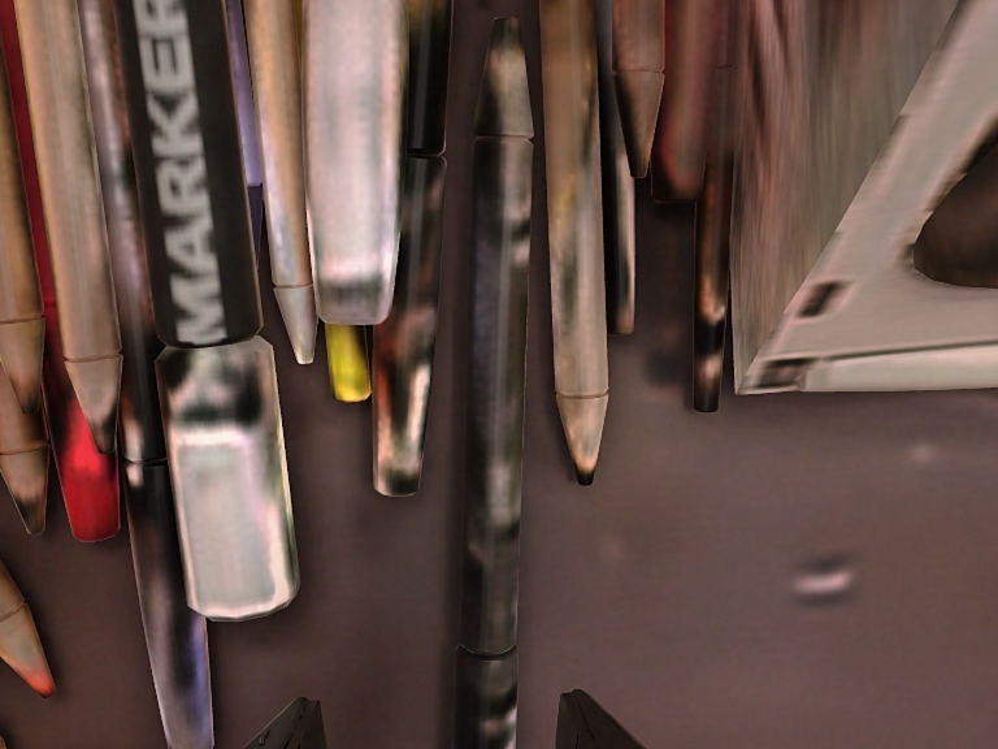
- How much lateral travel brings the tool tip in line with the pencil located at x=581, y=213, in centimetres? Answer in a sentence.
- The side-to-side move that centers the gripper on the pencil located at x=581, y=213 is 2.2 cm to the right.
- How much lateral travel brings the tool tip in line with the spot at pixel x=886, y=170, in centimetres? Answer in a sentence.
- The side-to-side move that centers the gripper on the spot at pixel x=886, y=170 is 4.6 cm to the right.
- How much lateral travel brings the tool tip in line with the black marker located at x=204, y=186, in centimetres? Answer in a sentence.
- The side-to-side move that centers the gripper on the black marker located at x=204, y=186 is 3.2 cm to the left.
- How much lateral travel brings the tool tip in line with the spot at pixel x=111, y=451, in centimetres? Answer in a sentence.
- The side-to-side move that centers the gripper on the spot at pixel x=111, y=451 is 5.0 cm to the left.
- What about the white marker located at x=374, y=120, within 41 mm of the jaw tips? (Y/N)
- N
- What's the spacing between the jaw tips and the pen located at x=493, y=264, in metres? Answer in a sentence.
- Right now, the pen located at x=493, y=264 is 0.066 m from the gripper tips.
